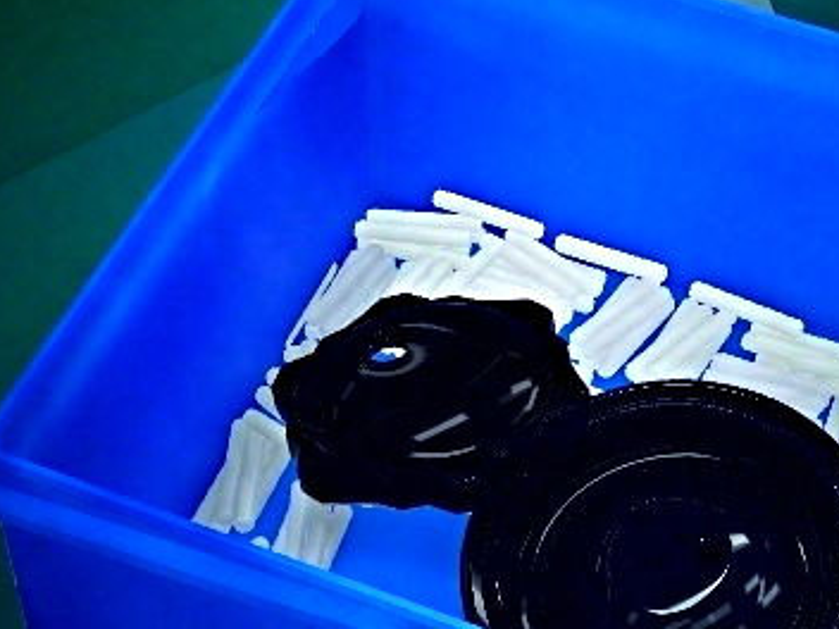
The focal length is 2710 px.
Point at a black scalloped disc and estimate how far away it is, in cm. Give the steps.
Location: (380, 439)
Edge pixels: (274, 397), (593, 410)
Apparent size = sqrt((593 - 274)**2 + (410 - 397)**2) = 319 px
Actual size ~ 4.9 cm
Distance = focal length * actual size / apparent size = 2710 * 4.9 / 319 = 41.6 cm
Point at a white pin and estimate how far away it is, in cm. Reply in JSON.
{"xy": [475, 272], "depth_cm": 43.3}
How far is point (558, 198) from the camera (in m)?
0.436
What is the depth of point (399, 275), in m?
0.438
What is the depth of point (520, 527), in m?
0.403
